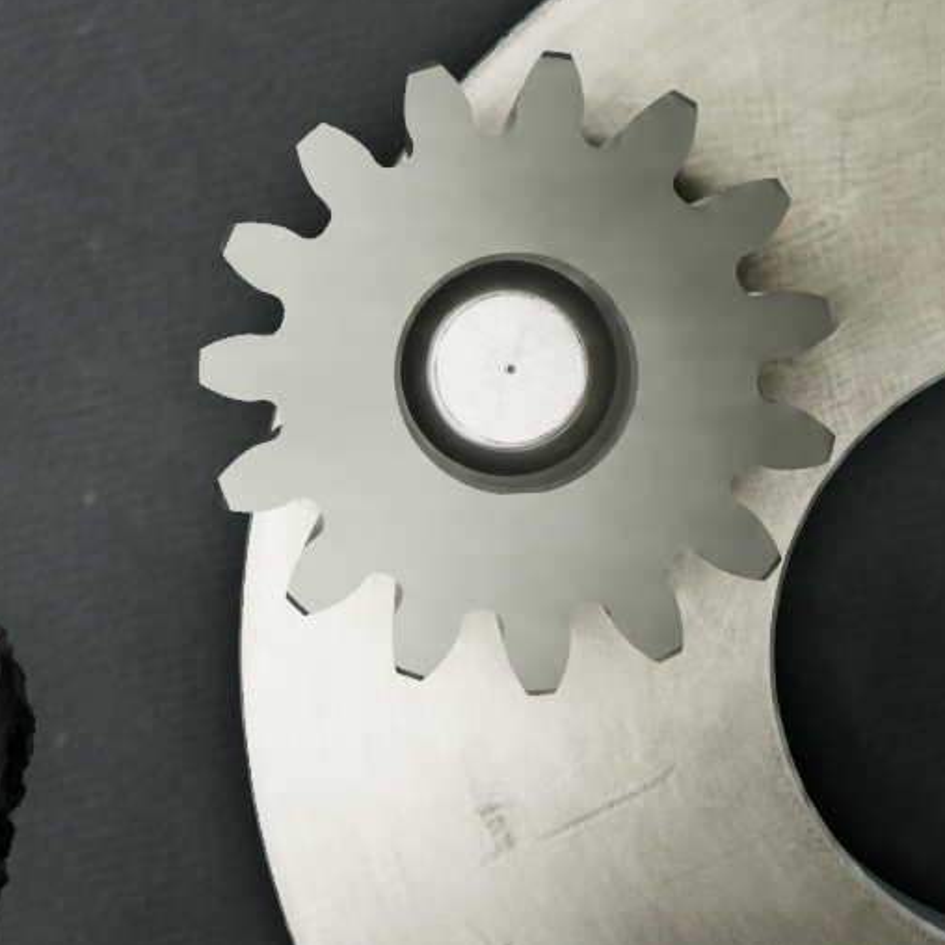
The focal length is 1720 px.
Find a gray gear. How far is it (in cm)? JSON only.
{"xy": [668, 378], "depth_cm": 11.2}
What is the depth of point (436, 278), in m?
0.113
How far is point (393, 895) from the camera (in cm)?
14.0
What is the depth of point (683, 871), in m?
0.139
